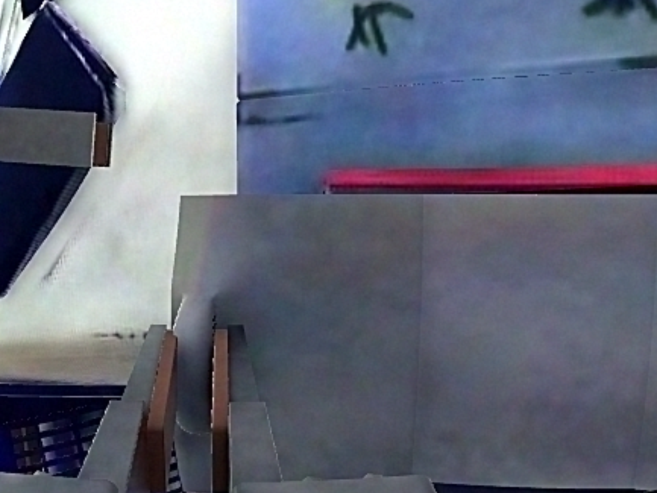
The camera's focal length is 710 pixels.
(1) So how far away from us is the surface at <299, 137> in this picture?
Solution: 23.9 cm
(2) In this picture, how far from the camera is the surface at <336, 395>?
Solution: 18.7 cm
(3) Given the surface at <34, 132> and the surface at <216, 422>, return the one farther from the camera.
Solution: The surface at <34, 132>
